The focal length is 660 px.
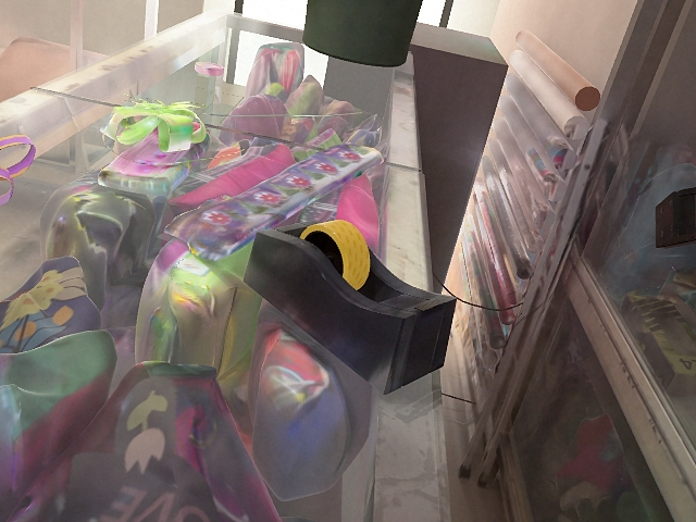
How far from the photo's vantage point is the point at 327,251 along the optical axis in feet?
1.46

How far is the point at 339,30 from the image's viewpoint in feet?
3.99

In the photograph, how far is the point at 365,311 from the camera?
1.287 ft

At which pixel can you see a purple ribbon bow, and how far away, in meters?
(8, 174), 0.516 meters

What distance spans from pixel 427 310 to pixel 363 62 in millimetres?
942

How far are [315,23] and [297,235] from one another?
884 mm

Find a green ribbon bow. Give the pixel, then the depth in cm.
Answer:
(176, 131), 58.0 cm

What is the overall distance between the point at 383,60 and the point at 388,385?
3.189ft

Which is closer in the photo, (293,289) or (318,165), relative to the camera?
(293,289)

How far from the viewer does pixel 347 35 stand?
3.992ft

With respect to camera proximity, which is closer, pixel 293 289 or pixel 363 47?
pixel 293 289

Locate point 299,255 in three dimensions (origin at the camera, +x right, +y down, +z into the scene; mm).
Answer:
(-31, -4, 427)

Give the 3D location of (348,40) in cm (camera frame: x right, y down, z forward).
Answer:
(0.1, -40.4, 122.1)

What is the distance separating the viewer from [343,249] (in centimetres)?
41.9

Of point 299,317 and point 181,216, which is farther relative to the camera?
point 181,216

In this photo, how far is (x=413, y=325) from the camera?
15.05 inches

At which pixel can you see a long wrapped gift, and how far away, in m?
(219, 222), 0.525 m

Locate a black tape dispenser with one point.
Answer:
(393, 353)

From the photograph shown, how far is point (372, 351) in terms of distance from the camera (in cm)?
39.3

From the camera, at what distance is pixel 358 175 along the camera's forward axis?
0.71 m

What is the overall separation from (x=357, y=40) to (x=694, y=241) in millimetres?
939
